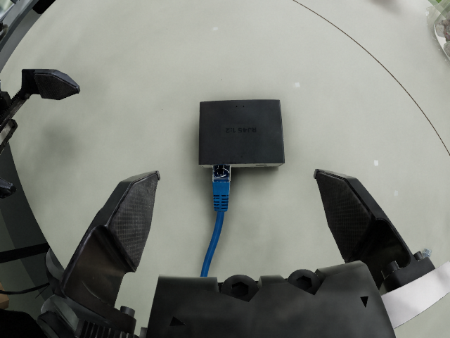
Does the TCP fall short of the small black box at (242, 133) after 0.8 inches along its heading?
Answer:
Yes.
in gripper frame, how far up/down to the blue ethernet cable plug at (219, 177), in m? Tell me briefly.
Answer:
Go 0.02 metres down.
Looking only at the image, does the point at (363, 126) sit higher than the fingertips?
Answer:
Yes.
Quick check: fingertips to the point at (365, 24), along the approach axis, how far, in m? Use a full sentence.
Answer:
The point at (365, 24) lies ahead of the gripper tips, along the gripper axis, by 0.13 metres.
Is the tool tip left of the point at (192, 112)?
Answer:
No.
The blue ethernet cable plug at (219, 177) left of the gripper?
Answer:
Yes.
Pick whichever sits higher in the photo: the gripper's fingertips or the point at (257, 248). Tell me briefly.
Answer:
The gripper's fingertips are higher in the photo.
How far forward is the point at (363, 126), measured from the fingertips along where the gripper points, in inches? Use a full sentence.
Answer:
Counting only the direction the gripper points, the point at (363, 126) is ahead of the jaw tips by 2 inches.
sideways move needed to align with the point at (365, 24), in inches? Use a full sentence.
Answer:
The left-right offset of the point at (365, 24) with respect to the end effector is 6 inches to the right.
